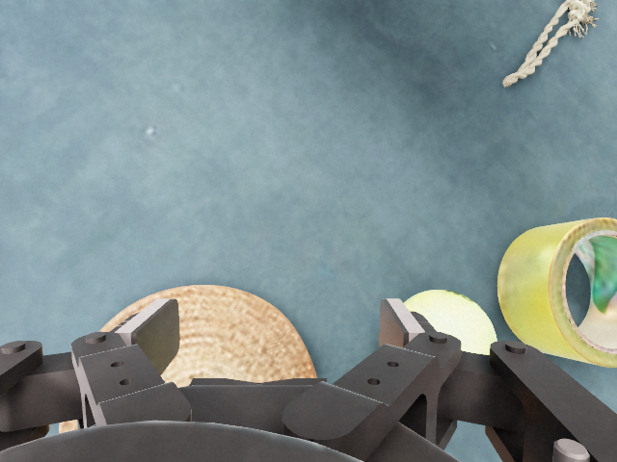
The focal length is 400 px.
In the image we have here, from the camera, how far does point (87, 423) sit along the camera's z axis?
8.6 cm

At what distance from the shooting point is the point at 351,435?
5.8 cm

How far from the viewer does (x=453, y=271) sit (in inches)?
11.70

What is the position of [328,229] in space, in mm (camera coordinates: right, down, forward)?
(14, -1, 279)

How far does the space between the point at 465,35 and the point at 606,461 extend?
13.32 inches

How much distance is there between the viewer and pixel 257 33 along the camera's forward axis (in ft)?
0.933

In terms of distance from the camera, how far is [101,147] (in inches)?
9.91

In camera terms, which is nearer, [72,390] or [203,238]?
[72,390]

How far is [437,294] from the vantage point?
24.5 cm

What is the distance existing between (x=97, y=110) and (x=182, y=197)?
7.7 cm

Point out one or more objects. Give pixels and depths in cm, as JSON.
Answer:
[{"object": "rope", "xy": [509, 80], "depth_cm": 32.2}, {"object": "frayed knot", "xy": [584, 16], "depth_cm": 34.6}]

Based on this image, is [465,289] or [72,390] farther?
[465,289]

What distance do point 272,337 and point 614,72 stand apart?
38.0 centimetres

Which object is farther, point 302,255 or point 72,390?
point 302,255

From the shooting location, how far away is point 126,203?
0.824ft

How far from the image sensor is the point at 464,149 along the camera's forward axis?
31.2 centimetres

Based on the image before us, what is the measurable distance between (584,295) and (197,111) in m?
0.332

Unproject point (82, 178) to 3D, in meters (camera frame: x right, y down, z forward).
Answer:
(-0.141, -0.033, 0.247)
